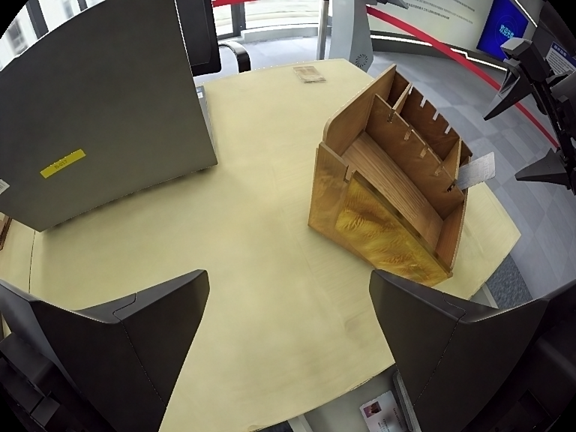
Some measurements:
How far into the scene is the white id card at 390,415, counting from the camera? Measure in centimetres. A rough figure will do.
23cm
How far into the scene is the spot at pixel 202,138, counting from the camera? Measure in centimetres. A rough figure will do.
24cm
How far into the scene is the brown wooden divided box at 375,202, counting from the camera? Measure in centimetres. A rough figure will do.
16cm
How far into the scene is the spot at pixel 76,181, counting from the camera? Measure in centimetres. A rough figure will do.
20cm
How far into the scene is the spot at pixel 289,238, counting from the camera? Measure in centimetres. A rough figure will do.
26cm
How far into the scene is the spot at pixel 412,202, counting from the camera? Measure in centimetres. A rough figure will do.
23cm
